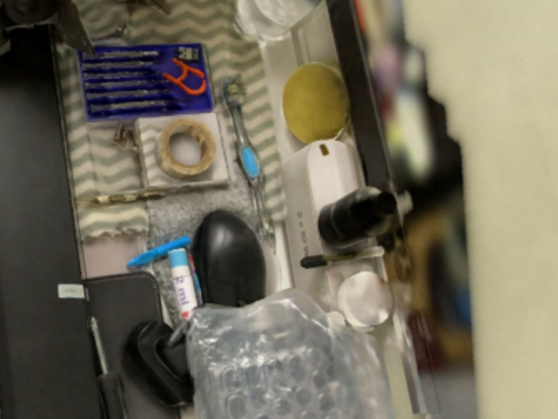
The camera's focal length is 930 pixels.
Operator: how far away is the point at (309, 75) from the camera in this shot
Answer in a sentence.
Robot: The distance from the camera to the point at (309, 75) comes out to 852 mm.
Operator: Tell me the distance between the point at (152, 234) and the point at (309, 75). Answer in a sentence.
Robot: The actual distance between the point at (152, 234) and the point at (309, 75) is close to 206 mm.
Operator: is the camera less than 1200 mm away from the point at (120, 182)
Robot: yes
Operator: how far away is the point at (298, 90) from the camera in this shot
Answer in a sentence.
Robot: The distance from the camera to the point at (298, 90) comes out to 851 mm.
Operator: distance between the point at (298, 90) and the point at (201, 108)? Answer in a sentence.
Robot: The distance from the point at (298, 90) to the point at (201, 108) is 91 mm.
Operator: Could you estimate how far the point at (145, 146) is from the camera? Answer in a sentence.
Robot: Looking through the camera, the point at (145, 146) is about 818 mm away.
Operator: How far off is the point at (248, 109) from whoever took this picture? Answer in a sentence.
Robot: Looking through the camera, the point at (248, 109) is about 885 mm away.
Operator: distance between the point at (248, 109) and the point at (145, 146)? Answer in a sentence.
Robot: The distance separating the point at (248, 109) and the point at (145, 146) is roughly 119 mm.
